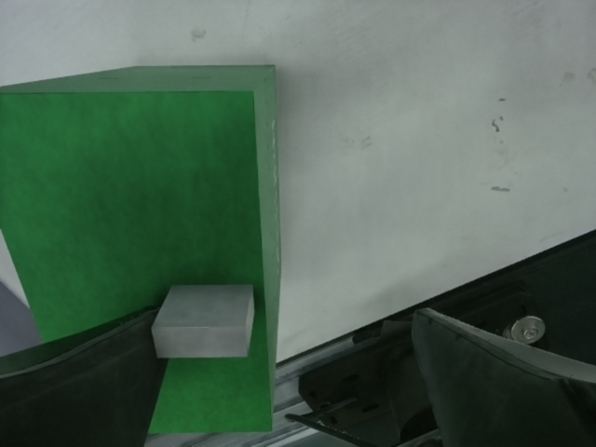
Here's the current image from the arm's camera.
- Please say if the point at (381,62) is on the left or right of the tool.
- Right.
- Measured only along the gripper's pointing direction, how far away from the fingertips is the point at (296,434)?
- 7.1 centimeters.
- How far do I shift left or right to line up with the point at (296,434)?
- Right 0.1 centimeters.
- In the direction the gripper is pointing, how far off is the point at (477,157)?
- 14.2 centimeters.
